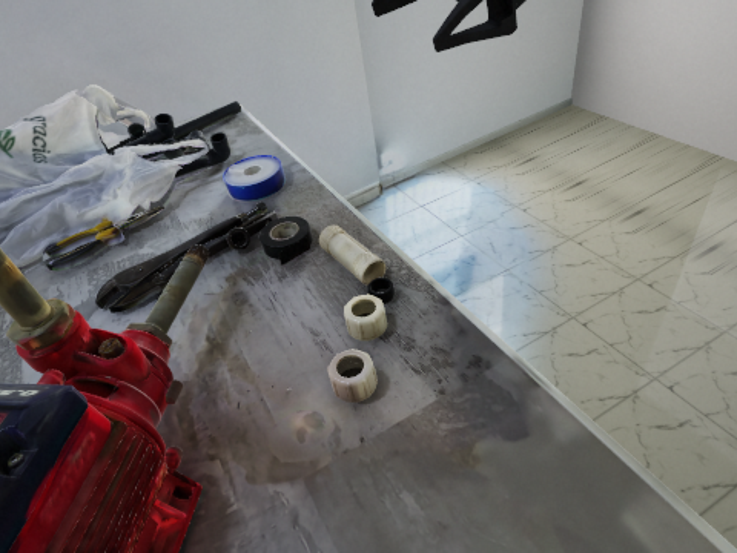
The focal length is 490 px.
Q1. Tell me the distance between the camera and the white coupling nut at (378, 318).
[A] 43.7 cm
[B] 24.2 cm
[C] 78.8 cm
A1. A

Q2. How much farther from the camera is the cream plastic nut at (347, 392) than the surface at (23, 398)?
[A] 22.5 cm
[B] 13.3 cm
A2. B

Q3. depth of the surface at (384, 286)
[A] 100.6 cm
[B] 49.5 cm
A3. B

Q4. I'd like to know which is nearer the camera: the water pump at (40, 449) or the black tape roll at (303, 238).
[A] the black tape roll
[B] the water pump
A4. B

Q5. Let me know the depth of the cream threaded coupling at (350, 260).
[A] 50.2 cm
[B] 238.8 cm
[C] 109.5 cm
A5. A

